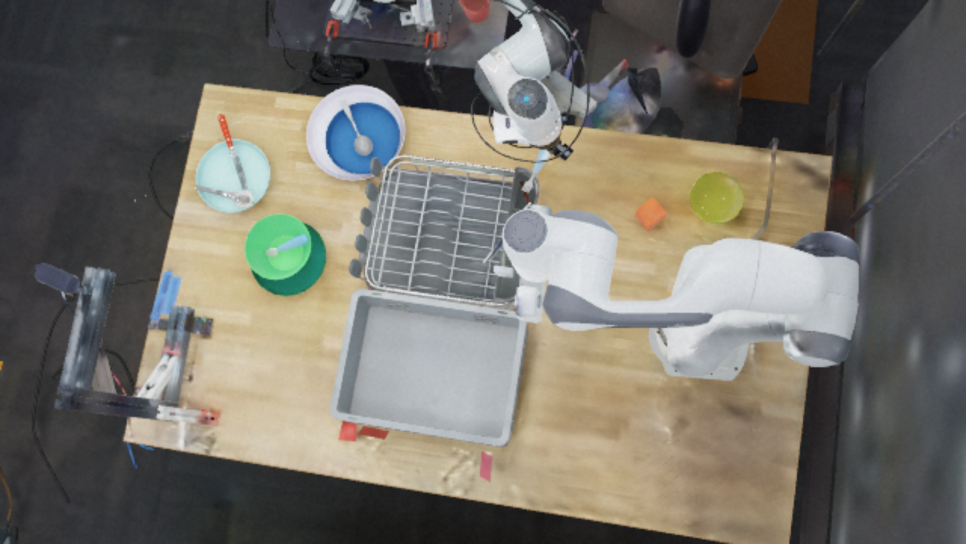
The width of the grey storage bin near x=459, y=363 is 0.40 m.
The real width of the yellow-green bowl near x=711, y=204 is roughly 0.12 m.
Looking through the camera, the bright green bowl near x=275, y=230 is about 2.27 m away.
